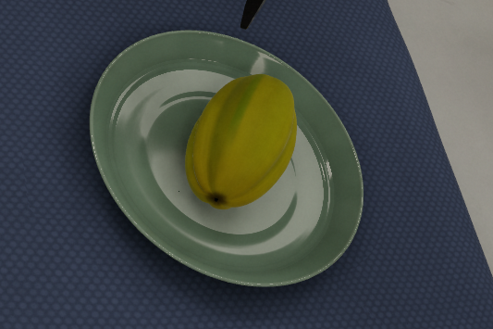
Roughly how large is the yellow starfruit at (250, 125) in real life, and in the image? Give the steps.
True span ≈ 9.6 cm
Opposite edges: (211, 205), (274, 77)
Span in pixels = sqrt((274 - 211)^2 + (205 - 77)^2) = 143 px
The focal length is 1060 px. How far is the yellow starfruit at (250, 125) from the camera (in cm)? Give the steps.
Distance = focal length * true span / span in pixels = 1060 * 9.6 / 143 = 71.2 cm
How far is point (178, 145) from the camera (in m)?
0.71
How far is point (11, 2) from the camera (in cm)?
73.3
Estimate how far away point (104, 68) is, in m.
0.73
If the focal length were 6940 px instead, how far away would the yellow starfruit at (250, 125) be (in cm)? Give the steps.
Distance = focal length * true span / span in pixels = 6940 * 9.6 / 143 = 465.9 cm
